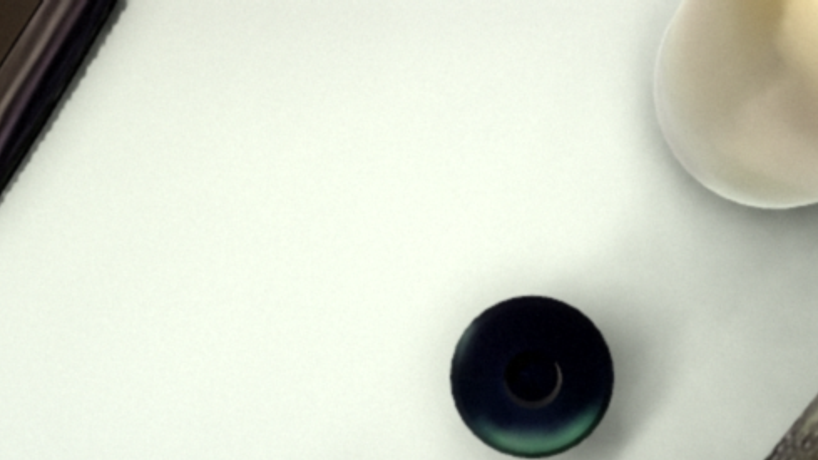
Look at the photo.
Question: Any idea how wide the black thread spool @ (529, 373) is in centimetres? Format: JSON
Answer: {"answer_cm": 3.5}

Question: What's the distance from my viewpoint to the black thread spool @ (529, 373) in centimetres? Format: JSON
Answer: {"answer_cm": 16.2}

